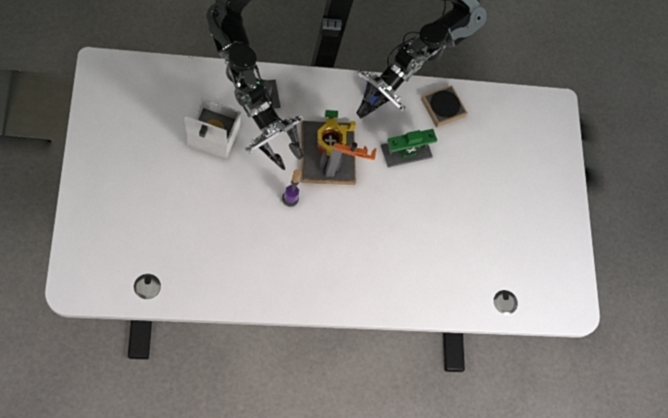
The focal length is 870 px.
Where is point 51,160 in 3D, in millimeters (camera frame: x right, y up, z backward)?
(-1009, 173, -3087)

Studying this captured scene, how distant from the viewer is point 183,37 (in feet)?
11.022

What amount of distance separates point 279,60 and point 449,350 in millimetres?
1289

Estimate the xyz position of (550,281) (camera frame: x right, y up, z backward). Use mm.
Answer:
(596, -199, -2384)

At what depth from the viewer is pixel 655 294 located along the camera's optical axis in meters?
3.242

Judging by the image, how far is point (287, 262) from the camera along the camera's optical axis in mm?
2291

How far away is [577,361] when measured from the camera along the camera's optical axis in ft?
10.154

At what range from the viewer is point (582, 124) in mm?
3480

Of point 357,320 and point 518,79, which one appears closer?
point 357,320

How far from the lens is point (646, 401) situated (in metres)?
3.078

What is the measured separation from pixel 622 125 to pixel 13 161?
7.705ft

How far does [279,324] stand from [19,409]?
3.496ft

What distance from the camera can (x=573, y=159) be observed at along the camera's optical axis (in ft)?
8.343

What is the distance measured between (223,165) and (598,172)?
169.2 cm

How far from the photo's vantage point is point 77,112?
2.364m

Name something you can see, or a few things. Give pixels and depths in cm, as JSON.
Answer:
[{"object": "fixture", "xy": [334, 159], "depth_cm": 228.2}, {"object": "warming plate", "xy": [448, 99], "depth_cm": 252.6}]

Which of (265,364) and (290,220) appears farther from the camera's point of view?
(265,364)

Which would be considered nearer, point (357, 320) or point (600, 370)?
point (357, 320)
